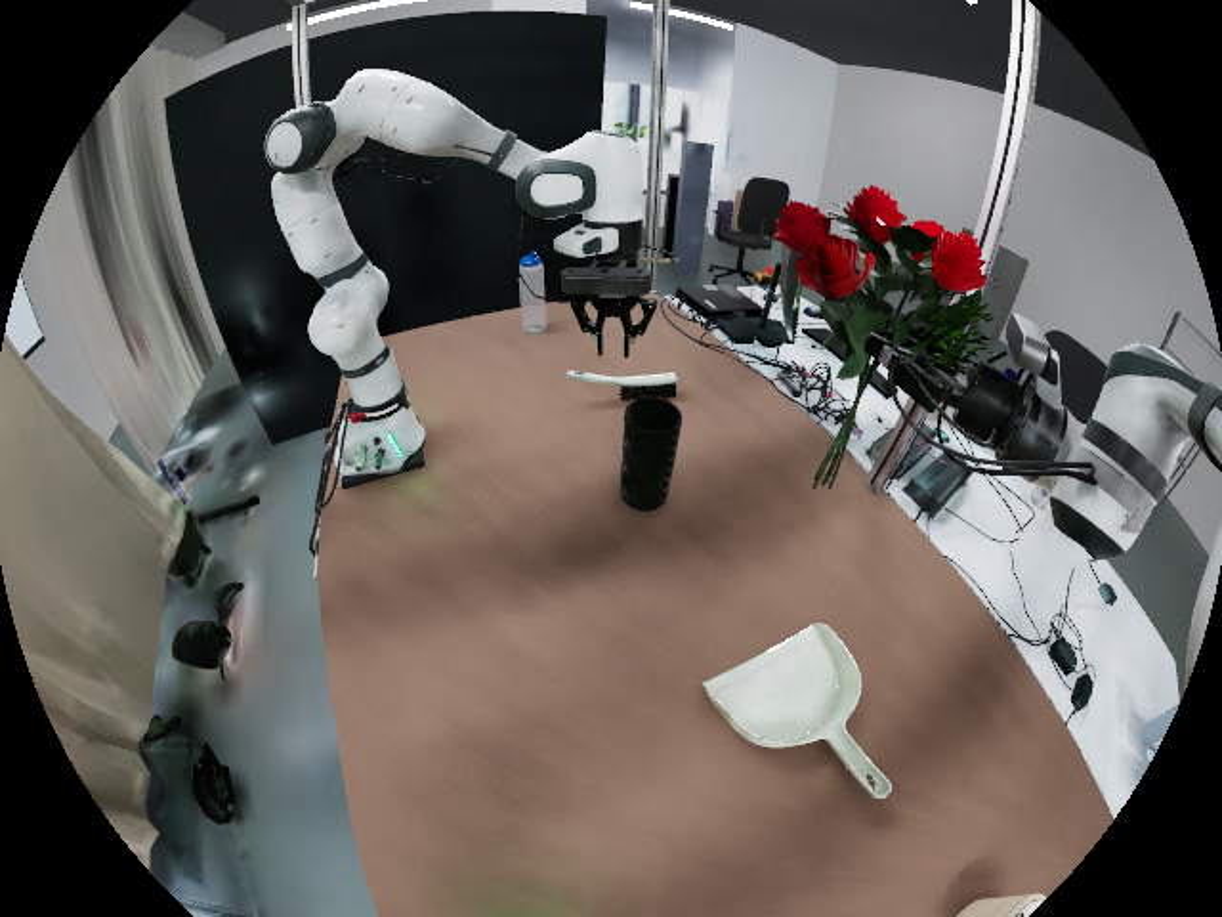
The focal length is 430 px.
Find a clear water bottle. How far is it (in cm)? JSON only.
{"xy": [535, 270], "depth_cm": 116.0}
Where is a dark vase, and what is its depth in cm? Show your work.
Location: (655, 421)
Edges: (645, 511), (654, 397)
Size in the image = √((654 - 645)² + (511 - 397)²) = 114 px
Physical size ≈ 21.1 cm
Depth = focal length · physical size / size in the image = 430 · 21.1 / 114 = 79.6 cm
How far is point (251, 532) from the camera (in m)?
1.510
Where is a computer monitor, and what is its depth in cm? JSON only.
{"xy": [772, 327], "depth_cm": 140.2}
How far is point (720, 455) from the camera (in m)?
0.920
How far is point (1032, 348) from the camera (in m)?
0.217
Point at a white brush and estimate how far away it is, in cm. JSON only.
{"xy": [657, 386], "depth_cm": 104.2}
